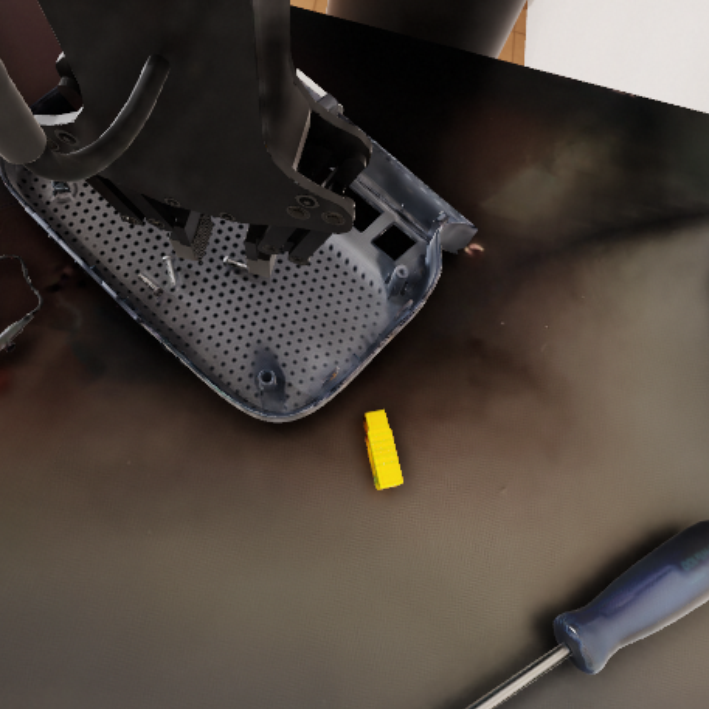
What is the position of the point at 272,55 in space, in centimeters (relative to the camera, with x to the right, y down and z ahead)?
(-1.7, -6.2, 12.3)

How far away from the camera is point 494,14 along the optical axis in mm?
352

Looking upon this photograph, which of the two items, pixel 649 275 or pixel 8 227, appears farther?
pixel 649 275

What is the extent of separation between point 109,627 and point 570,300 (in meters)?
0.24

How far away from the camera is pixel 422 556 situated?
9.10 inches

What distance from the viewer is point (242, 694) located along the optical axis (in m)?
0.21

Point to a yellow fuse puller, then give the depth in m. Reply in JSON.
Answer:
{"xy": [379, 442], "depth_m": 0.236}

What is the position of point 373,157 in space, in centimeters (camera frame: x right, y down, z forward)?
(0.9, -8.9, 26.4)

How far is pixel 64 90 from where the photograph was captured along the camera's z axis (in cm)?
16.6

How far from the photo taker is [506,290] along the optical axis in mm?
276

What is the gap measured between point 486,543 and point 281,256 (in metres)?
0.15

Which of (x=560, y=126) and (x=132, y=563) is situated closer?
(x=132, y=563)

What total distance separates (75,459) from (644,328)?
0.26m

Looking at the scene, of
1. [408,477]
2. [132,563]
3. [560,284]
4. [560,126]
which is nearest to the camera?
[132,563]

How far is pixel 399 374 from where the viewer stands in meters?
0.25

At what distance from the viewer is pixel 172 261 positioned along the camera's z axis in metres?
0.25

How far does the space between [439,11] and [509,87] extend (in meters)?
0.07

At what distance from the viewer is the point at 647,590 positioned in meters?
0.22
